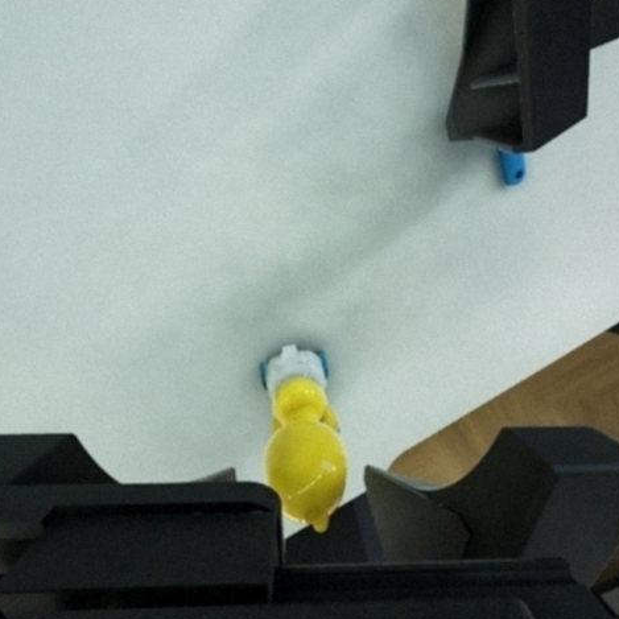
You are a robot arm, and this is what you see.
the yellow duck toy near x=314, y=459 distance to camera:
0.12 metres
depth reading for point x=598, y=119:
0.19 metres
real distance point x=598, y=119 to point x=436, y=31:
0.13 metres
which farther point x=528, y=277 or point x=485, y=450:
point x=485, y=450
